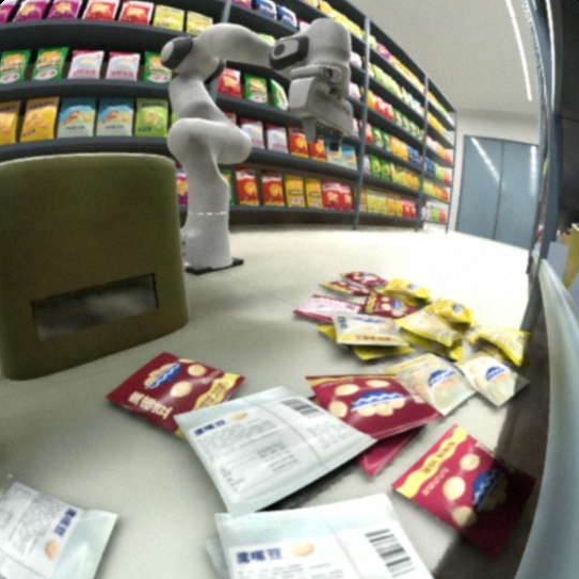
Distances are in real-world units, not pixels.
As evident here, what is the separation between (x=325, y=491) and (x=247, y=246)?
1.007m

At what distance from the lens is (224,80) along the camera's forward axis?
1.133 meters

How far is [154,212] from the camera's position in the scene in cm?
33.7

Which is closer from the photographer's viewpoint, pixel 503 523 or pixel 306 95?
pixel 503 523

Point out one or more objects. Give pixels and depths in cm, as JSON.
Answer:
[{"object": "red packet", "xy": [480, 473], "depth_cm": 15.6}, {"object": "white packet", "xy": [256, 457], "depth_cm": 16.7}, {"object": "green stool", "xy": [54, 250], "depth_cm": 24.1}]

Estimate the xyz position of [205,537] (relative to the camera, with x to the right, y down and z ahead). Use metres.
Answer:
(-0.055, 0.158, 0.127)

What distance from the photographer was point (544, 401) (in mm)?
252

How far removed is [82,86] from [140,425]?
128.9 centimetres

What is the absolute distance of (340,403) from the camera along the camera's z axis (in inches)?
9.03

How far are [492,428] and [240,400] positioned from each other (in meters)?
0.265

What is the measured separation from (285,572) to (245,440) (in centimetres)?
9.9

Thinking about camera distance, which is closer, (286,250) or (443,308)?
(443,308)

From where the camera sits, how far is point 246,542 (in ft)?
0.362

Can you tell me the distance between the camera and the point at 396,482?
17.2 cm

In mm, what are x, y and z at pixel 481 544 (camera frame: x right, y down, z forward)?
(128, 168, 103)

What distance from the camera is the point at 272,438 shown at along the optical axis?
0.601 ft

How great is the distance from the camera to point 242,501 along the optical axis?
140 millimetres

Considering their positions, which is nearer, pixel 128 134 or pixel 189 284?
pixel 189 284
